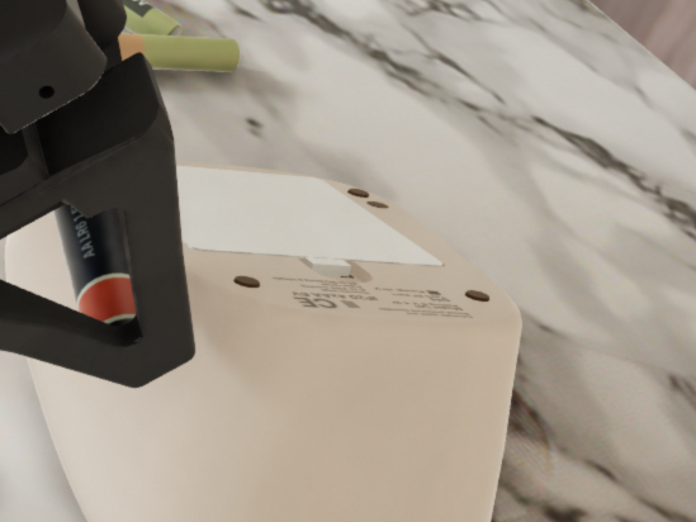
the blood pressure monitor located at <327, 412> distance from viewpoint - 0.45 m.
dist the blood pressure monitor located at <327, 412> to the white battery cover located at <212, 209> - 0.08 m.
range to the white battery cover located at <212, 209> - 0.50 m.
depth at pixel <95, 131> - 0.34 m.
